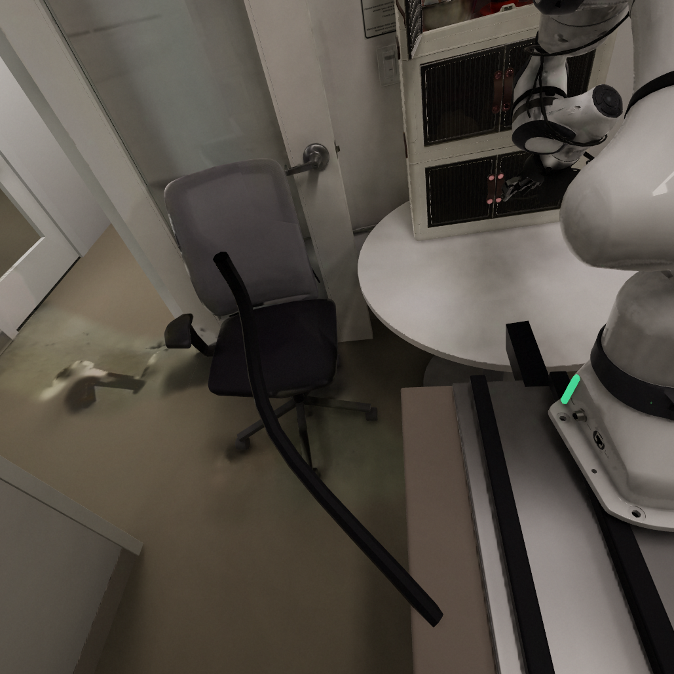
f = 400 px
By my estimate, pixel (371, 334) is 2.02 metres from the camera.
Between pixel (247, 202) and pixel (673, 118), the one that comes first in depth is pixel (673, 118).
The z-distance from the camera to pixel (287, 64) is 1.15 metres.
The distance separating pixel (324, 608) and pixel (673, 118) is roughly 1.48 metres.
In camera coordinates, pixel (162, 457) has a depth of 1.81 metres.
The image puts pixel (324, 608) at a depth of 1.33 metres.
